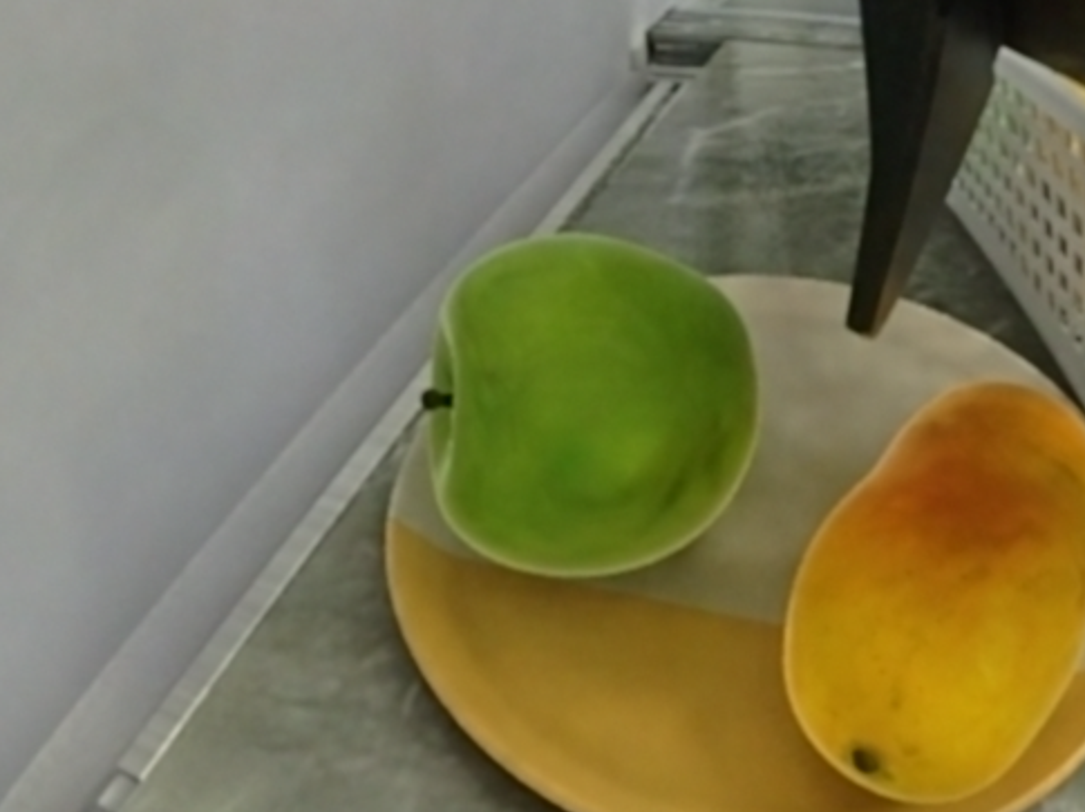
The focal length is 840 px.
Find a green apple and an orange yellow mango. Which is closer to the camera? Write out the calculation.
Green apple: at (623, 437), depth ≈ 15.7 cm
Orange yellow mango: at (891, 678), depth ≈ 12.1 cm
Comparison: 12.1 < 15.7
Closer: orange yellow mango
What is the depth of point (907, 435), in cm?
16.8
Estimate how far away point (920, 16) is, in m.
0.109
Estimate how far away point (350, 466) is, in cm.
28.4
